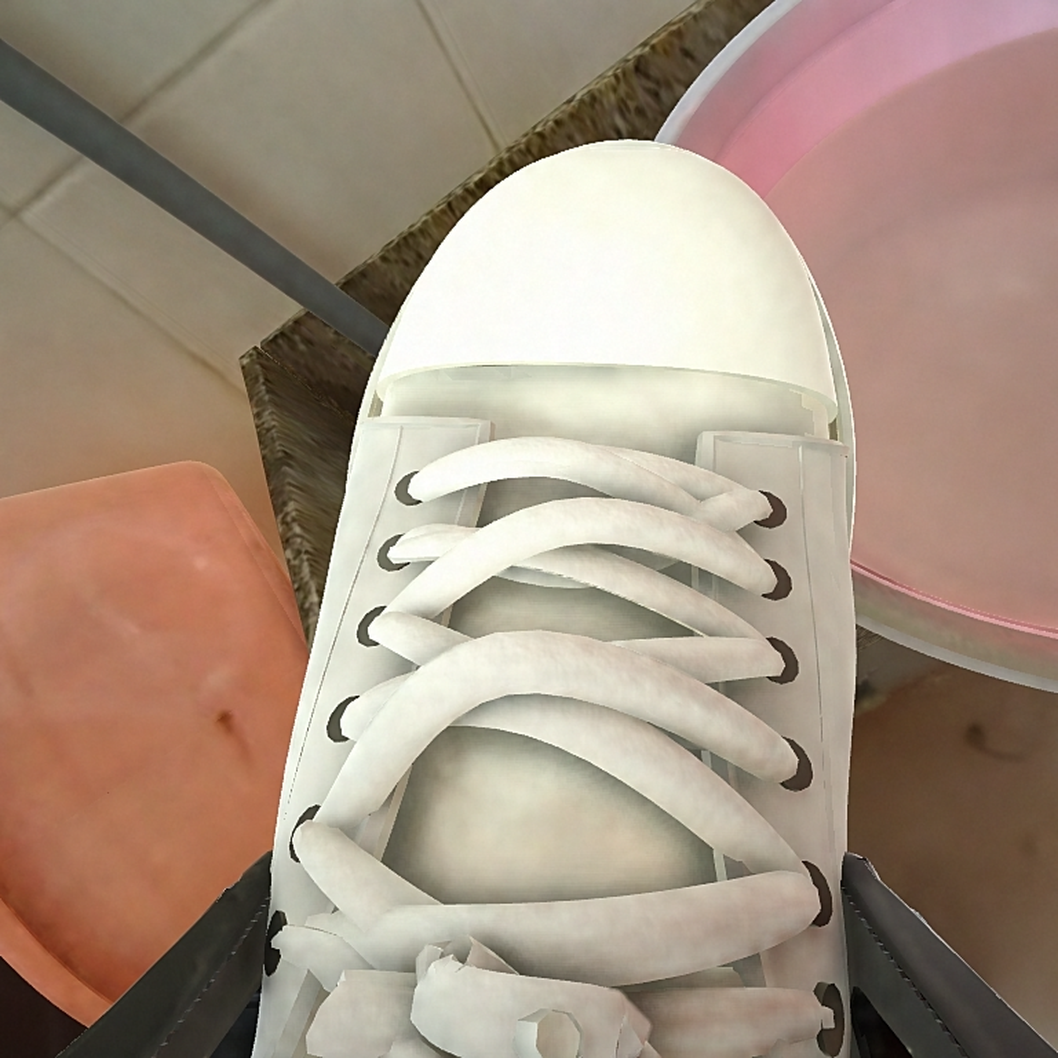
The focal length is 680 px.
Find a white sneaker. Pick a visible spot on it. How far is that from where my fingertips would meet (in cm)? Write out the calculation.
Where the fingertips would meet: at (556, 882), depth ≈ 9.2 cm
White sneaker: at (499, 682), depth ≈ 6.9 cm
Forward = object depth - fingertip depth = 6.9 - 9.2 = -2.3 cm
Right of the fingertips ≈ -0.7 cm
Down from the fingertips ≈ -3.2 cm
Distance = sqrt(forward^2 + right^2 + down^2) = sqrt((-2.3)^2 + (-0.7)^2 + (-3.2)^2) = 4.0 cm
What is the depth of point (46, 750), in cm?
30.3
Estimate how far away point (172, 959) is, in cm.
7.1
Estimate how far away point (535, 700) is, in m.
0.072
